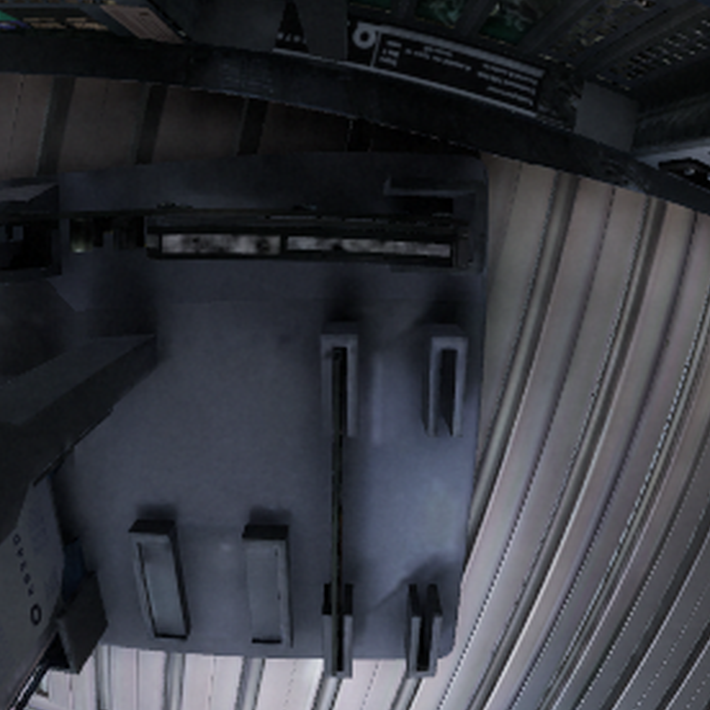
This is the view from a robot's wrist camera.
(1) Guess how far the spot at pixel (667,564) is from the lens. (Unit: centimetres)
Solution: I'd estimate 24.7 cm.
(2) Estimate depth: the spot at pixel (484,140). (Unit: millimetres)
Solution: It's 188 mm away.
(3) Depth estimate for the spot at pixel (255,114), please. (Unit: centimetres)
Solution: Approximately 20.8 cm.
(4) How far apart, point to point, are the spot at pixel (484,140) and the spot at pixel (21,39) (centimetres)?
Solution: Estimated: 17.4 cm.
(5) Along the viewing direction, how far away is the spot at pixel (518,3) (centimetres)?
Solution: 17.2 cm, roughly.
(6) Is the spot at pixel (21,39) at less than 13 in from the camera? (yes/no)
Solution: yes
